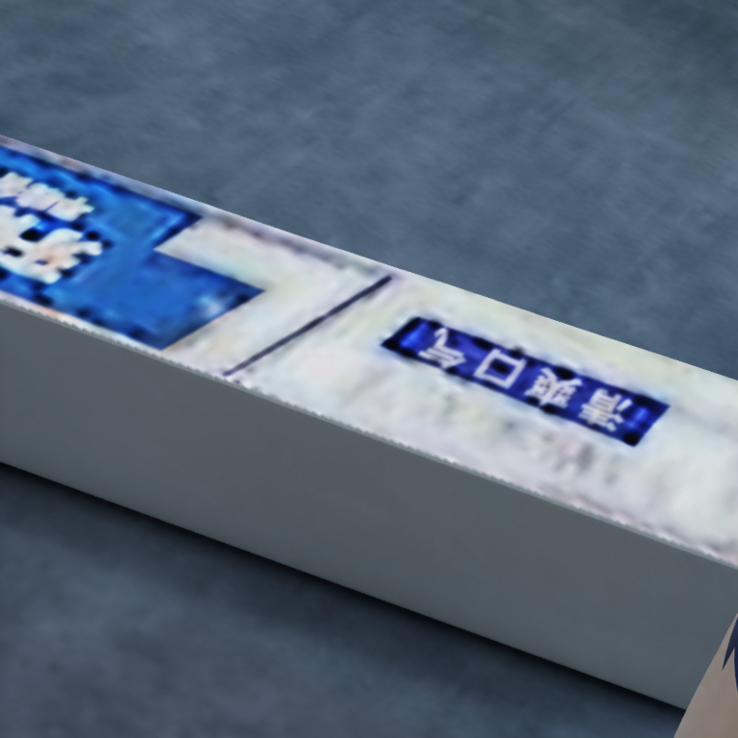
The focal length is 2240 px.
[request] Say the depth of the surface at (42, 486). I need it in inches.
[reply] Estimated at 18.7 in.
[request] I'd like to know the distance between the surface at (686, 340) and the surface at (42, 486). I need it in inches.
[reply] Close to 6.5 in.
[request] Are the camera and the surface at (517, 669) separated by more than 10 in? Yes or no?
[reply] Yes.
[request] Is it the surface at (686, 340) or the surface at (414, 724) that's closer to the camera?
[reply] That would be the surface at (414, 724).
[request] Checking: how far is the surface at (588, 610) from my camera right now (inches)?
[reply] About 17.6 in.
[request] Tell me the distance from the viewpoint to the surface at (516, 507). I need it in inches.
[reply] Somewhere near 17.2 in.
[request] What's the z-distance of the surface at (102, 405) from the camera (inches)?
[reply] Depth: 17.9 in.
